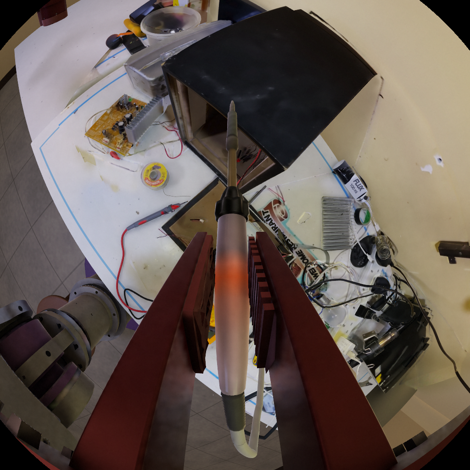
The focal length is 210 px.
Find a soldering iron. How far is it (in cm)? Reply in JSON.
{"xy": [235, 300], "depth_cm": 6.9}
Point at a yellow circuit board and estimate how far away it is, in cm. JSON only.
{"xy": [137, 114], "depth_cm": 30.1}
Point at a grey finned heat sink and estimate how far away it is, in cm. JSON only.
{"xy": [339, 225], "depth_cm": 44.2}
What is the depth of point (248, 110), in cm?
16.7
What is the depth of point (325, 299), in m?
0.417
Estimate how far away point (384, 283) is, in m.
0.440
